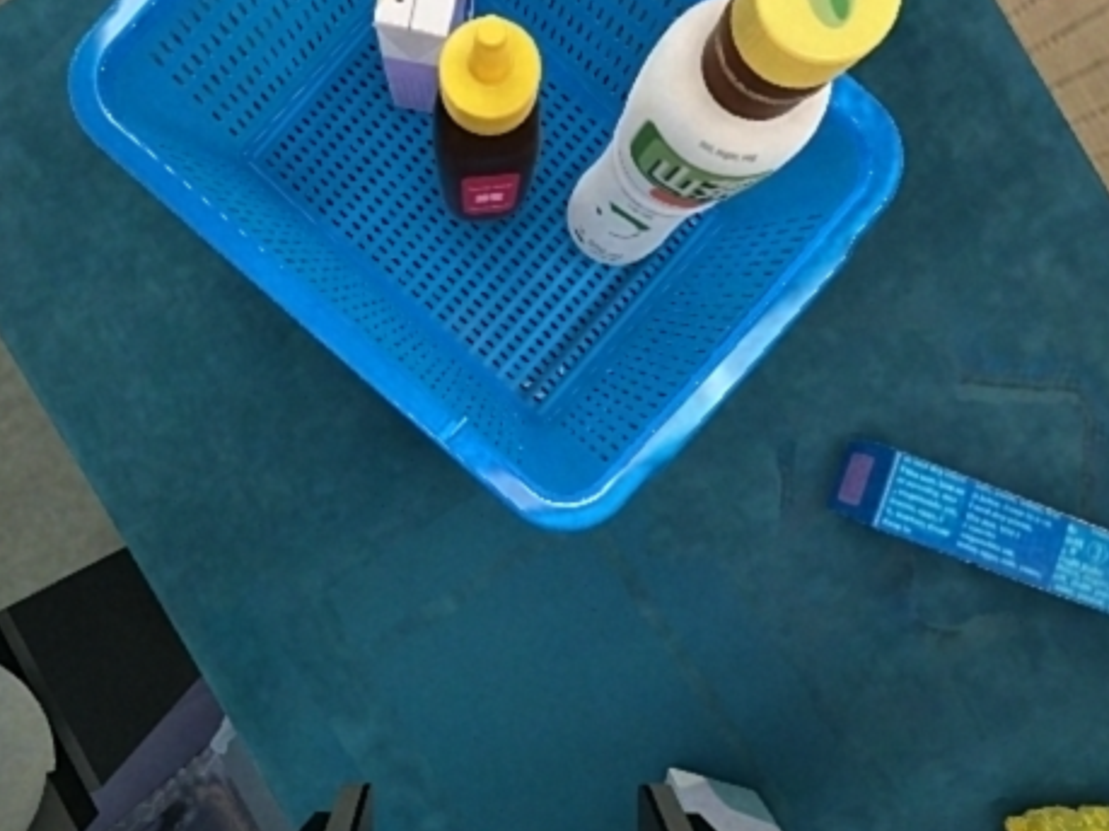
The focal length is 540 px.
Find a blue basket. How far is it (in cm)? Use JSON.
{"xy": [813, 194], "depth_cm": 29.9}
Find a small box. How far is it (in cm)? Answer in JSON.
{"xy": [414, 3], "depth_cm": 27.8}
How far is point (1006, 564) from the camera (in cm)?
33.1
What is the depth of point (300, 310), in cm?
26.4
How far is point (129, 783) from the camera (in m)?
0.538
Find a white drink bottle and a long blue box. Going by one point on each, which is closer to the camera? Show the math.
White drink bottle: pixel (713, 131), depth ≈ 18.4 cm
Long blue box: pixel (986, 520), depth ≈ 33.1 cm
Comparison: 18.4 < 33.1
Closer to the camera: white drink bottle
